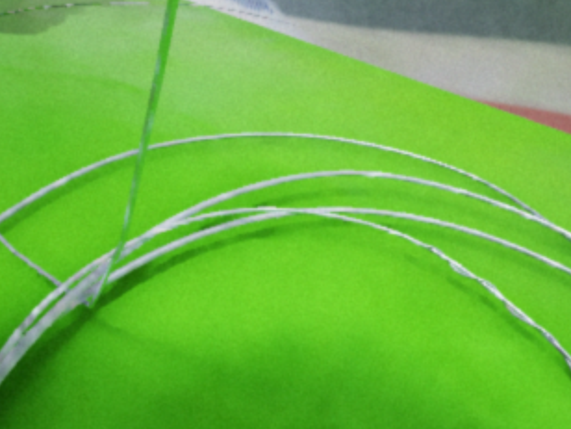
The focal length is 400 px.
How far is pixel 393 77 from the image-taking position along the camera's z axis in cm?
31.2

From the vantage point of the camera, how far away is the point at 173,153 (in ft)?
0.58

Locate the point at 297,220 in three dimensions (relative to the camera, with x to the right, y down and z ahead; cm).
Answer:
(0.5, 0.2, 15.3)

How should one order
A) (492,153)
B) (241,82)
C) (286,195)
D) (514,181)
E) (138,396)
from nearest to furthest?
(138,396), (286,195), (514,181), (492,153), (241,82)

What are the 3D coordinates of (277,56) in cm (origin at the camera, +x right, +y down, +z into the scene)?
(-0.5, -11.7, 30.6)

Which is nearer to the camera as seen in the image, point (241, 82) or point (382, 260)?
point (382, 260)

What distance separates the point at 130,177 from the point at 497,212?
0.513ft

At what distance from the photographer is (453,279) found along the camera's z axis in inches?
5.44

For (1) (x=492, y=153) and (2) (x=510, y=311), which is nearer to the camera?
(2) (x=510, y=311)

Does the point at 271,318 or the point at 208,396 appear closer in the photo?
the point at 208,396

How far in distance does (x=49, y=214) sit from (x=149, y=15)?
0.26m

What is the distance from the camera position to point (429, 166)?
0.20m

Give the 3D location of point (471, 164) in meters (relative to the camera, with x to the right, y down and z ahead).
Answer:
(0.100, -0.027, 0.213)

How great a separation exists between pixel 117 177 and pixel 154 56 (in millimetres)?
139

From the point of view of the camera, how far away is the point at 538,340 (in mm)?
121

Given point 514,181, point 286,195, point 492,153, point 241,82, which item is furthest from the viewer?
point 241,82

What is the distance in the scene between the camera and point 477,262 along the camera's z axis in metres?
0.15

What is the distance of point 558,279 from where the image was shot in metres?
0.15

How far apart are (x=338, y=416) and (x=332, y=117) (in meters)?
0.17

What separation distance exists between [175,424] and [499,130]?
0.838 ft

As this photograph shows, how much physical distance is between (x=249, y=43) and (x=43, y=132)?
0.623 ft

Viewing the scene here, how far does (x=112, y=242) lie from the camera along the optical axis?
0.427 feet

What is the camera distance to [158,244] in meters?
0.13
